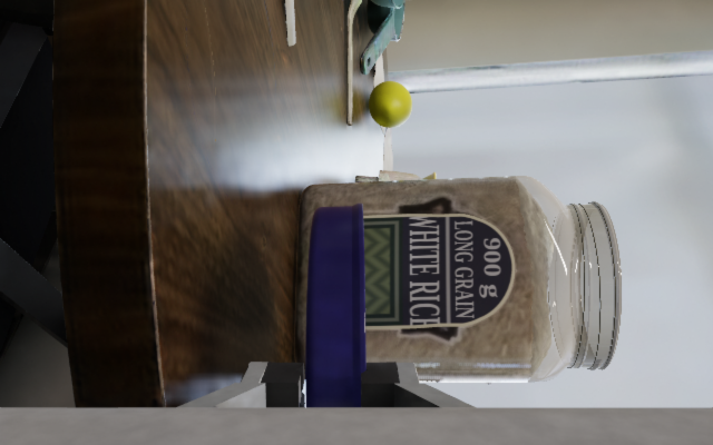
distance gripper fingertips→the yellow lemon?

about 448 mm

